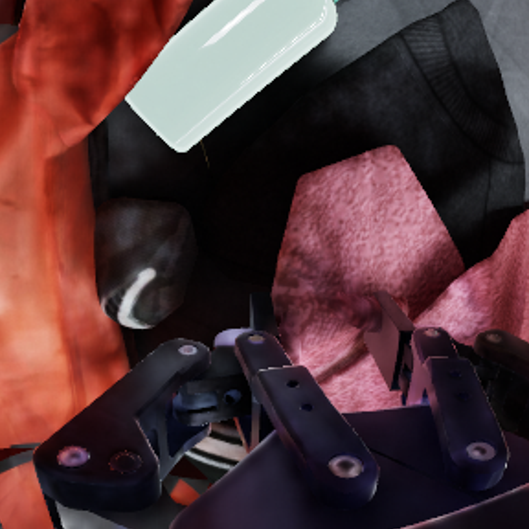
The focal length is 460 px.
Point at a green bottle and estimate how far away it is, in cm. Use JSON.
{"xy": [303, 11], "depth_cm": 15.9}
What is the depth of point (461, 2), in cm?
16.2
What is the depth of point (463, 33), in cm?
16.3
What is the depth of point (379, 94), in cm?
17.3
